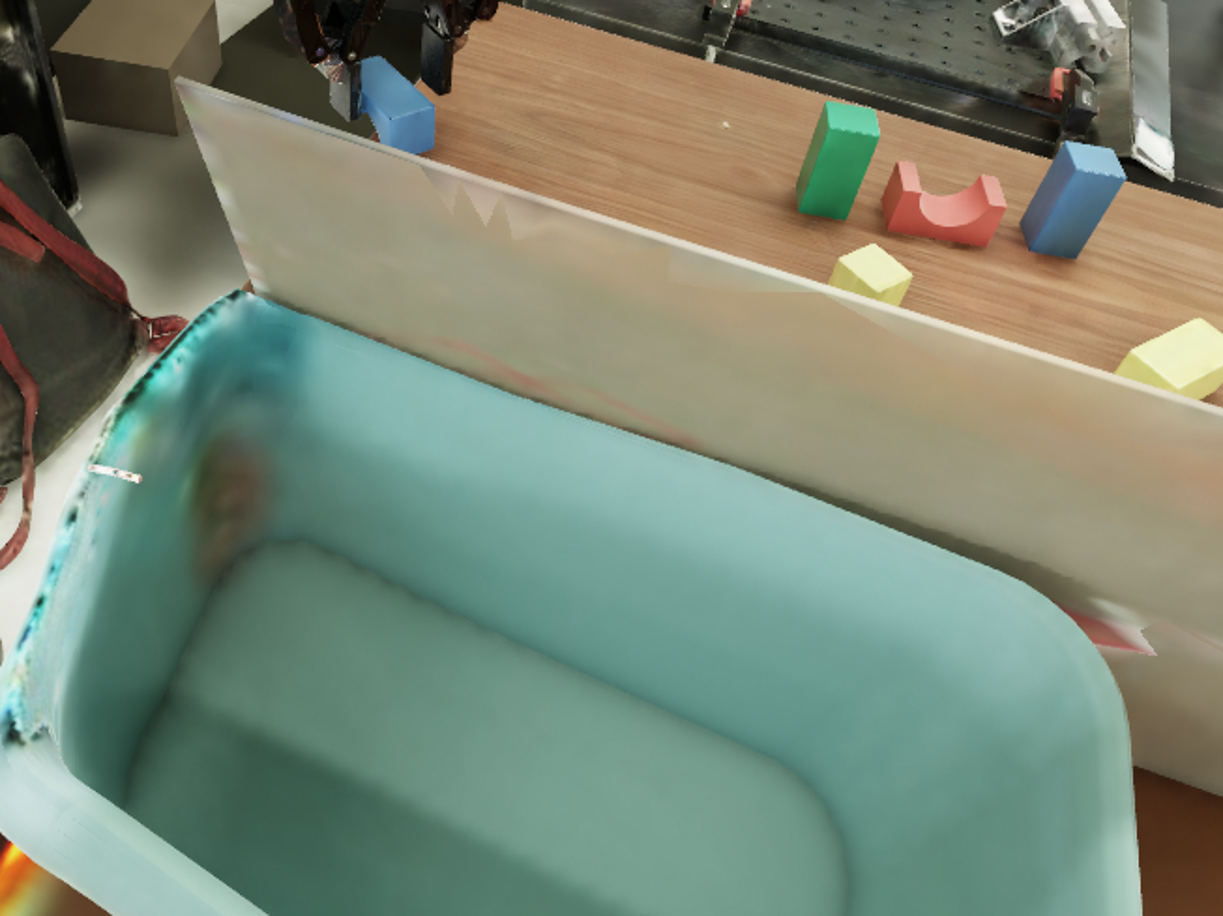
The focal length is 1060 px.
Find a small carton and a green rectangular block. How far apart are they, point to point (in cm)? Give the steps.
Small carton: at (132, 75), depth ≈ 171.7 cm
Green rectangular block: at (830, 182), depth ≈ 59.7 cm
Difference across the image ≈ 92.1 cm
Depth difference = 171.7 - 59.7 = 112.0 cm
Total distance = √(difference across the image² + depth difference²) = √(92.1² + 112.0²) = 145.0 cm
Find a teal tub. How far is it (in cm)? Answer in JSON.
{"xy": [309, 641], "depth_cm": 53.2}
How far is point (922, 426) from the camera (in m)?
0.363
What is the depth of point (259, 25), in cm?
208.2
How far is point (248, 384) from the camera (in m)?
0.492
